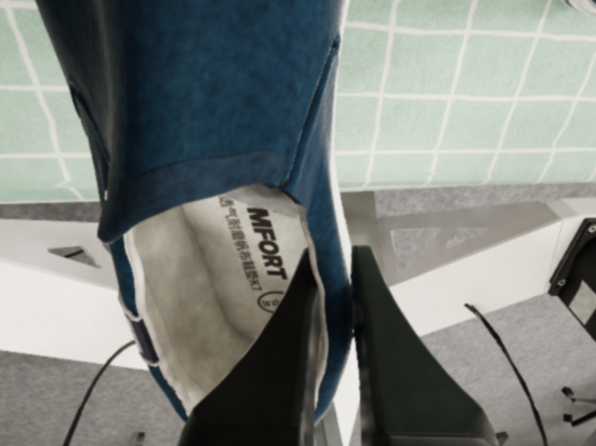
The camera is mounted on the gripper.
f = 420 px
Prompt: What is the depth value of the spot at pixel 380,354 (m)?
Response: 0.095

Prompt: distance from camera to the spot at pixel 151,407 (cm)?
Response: 175.1

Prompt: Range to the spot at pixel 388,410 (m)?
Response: 0.079

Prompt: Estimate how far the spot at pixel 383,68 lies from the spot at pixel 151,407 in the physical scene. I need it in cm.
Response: 183.4

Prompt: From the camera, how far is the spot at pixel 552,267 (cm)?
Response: 39.5

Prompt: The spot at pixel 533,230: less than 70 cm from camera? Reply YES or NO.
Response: YES

